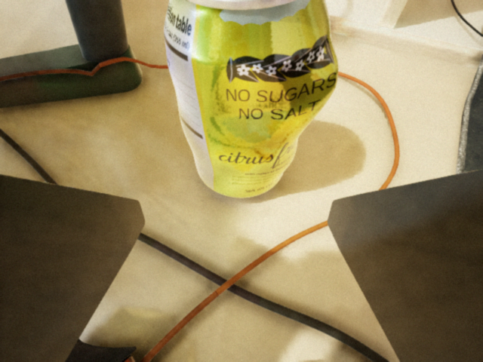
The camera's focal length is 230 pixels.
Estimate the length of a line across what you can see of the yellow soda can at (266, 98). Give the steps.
Physical size ≈ 6.9 cm
Edge pixels: (176, 98), (329, 98)
Apparent size = 329 − 176 = 153 px
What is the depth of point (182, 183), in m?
0.17
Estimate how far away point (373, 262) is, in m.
0.06
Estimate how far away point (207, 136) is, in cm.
11.1
